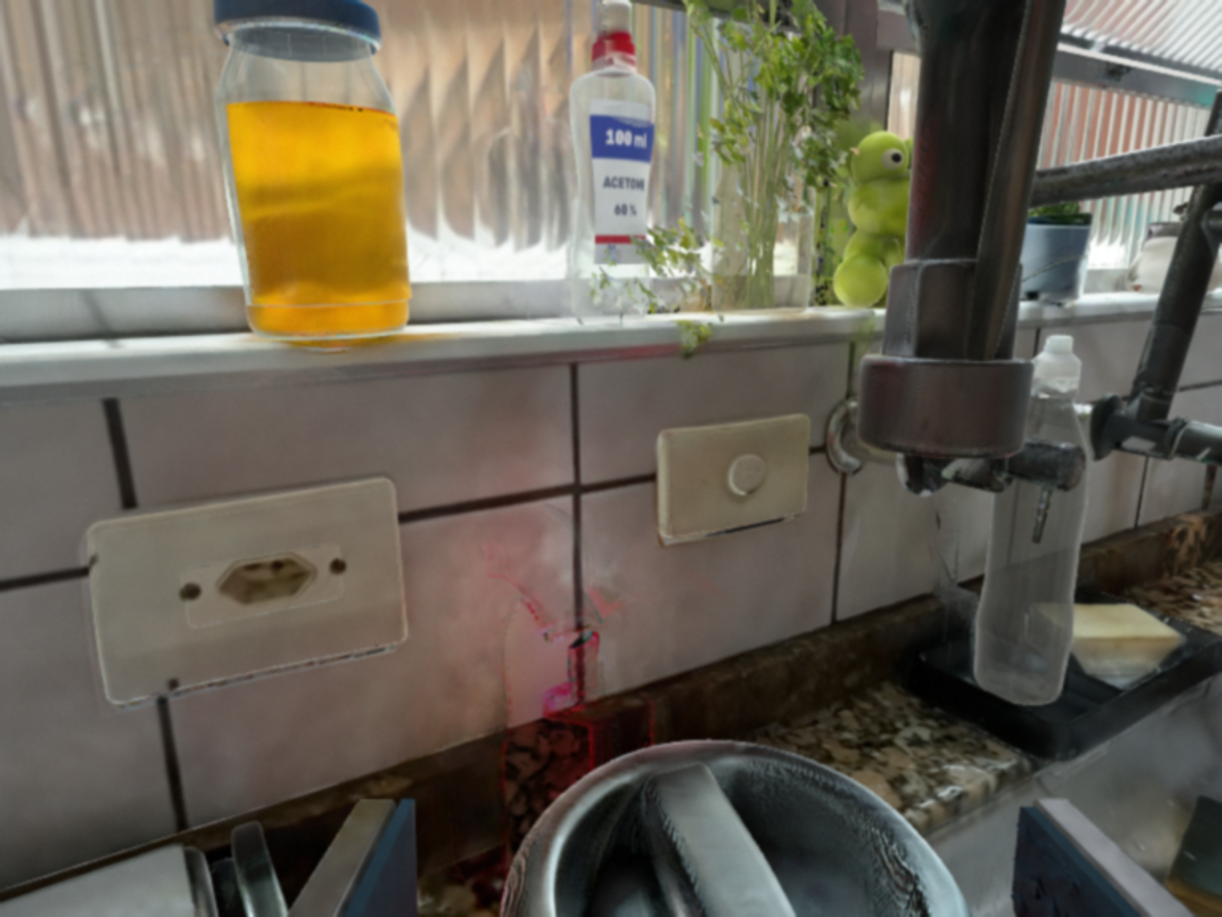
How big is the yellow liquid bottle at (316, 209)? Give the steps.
Physical size ≈ 11.9 cm
Opposite edges: (298, 28), (329, 338)
Apparent size = √((329 − 298)² + (338 − 28)²) = 312 px
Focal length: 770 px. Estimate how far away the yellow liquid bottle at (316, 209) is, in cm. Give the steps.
Distance = focal length × physical size ÷ apparent size = 770 × 11.9 ÷ 312 = 29.4 cm
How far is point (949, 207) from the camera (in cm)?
21.8
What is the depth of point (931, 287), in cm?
22.0
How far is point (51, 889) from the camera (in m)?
0.278
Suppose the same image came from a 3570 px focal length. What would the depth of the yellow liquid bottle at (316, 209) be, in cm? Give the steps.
Distance = focal length × physical size ÷ apparent size = 3570 × 11.9 ÷ 312 = 136.2 cm
